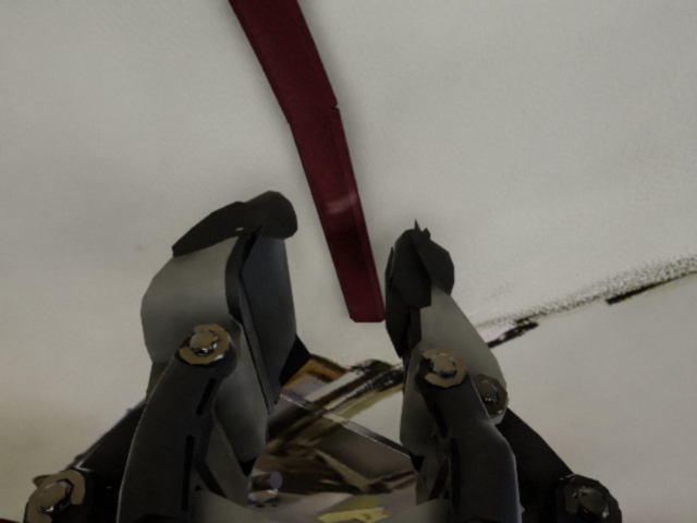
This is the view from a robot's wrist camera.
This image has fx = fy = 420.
How far to the left or right of where the gripper is pointing is the point at 258,58, in cm? No need to be exact.
2 cm left

With a tolerance of 3 cm, is the gripper pointed at the point at 285,7? Write 1 for yes and 0 for no.
0

can u tell if the point at 277,44 is left or right of gripper
left

How far ahead of your fingertips is the point at 277,44, counting only the way the gripper faces, in cm? No need to be exact.
2 cm

How far must I push the gripper forward so the fingertips line up with the point at 258,58, in cm? No need to be exact.
2 cm

